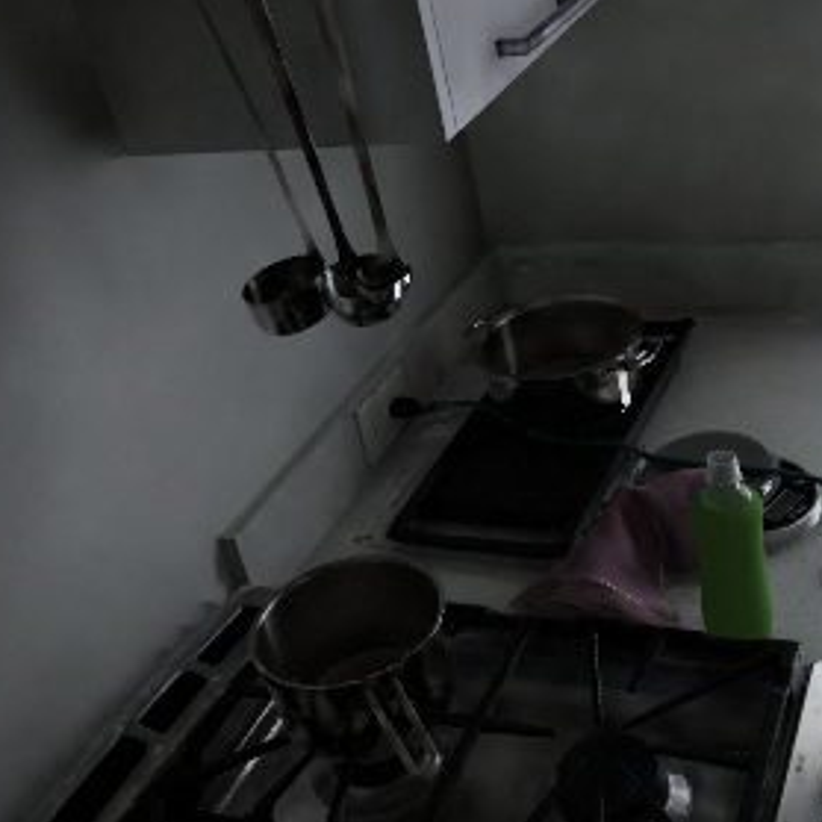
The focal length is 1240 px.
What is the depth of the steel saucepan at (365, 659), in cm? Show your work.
Real size ≈ 18.0 cm
Edges: (247, 644), (456, 671)
Size in pixels = √((456 - 247)² + (671 - 644)²) = 211 px
Depth = focal length · real size / size in pixels = 1240 · 18.0 / 211 = 105.8 cm
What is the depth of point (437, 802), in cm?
100.8
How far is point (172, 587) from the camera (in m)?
1.220
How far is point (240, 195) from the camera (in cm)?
129.4
